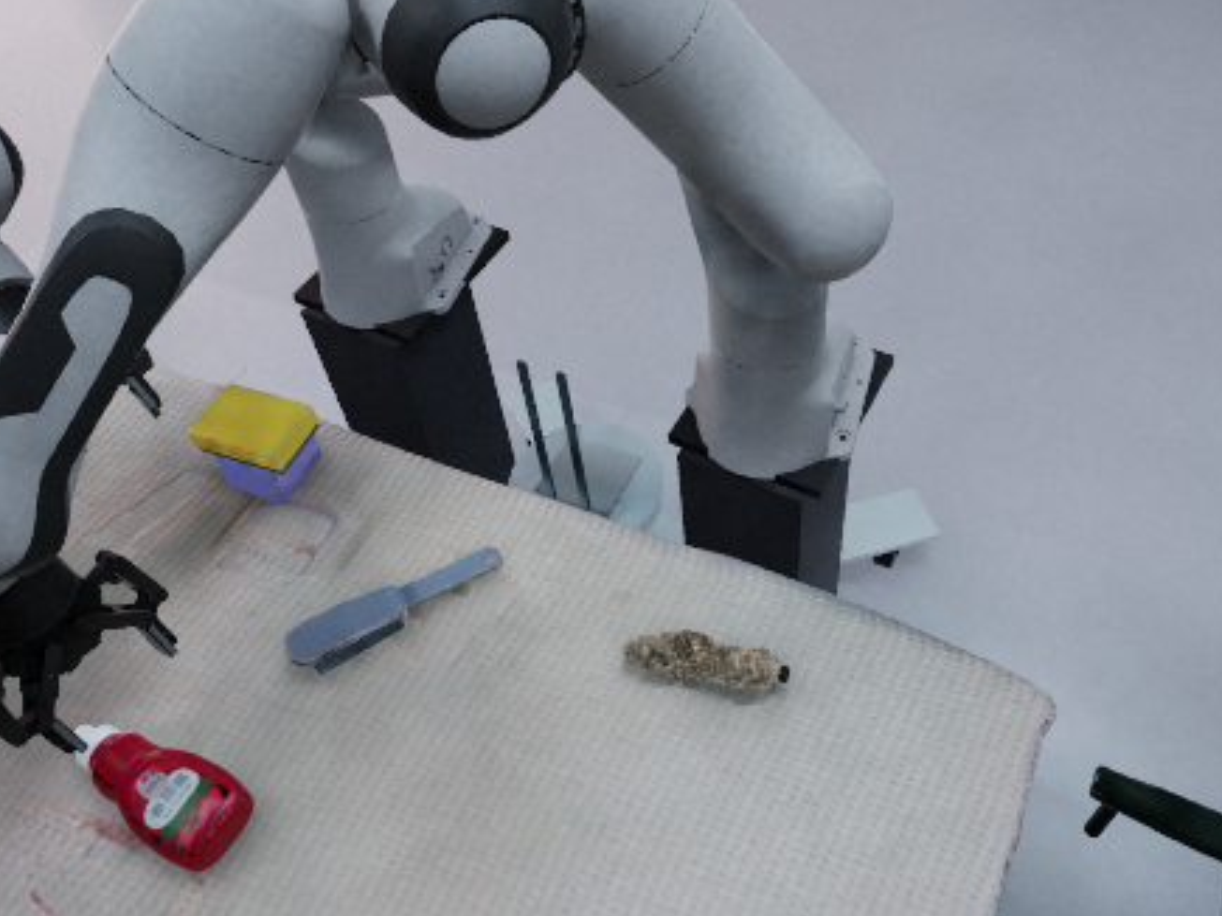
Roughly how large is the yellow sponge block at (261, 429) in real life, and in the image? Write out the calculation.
Real size ≈ 10.6 cm
Endpoints: (202, 413), (306, 442)
Apparent size = √((306 - 202)² + (442 - 413)²) = 108 px
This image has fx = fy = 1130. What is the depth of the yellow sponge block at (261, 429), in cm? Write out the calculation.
Distance = focal length × real size / apparent size = 1130 × 10.6 / 108 = 110.9 cm
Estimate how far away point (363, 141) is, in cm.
115.6
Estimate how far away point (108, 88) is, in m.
0.620
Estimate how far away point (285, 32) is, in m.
0.613
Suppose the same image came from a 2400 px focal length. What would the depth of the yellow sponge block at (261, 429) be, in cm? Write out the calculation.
Distance = focal length × real size / apparent size = 2400 × 10.6 / 108 = 235.6 cm
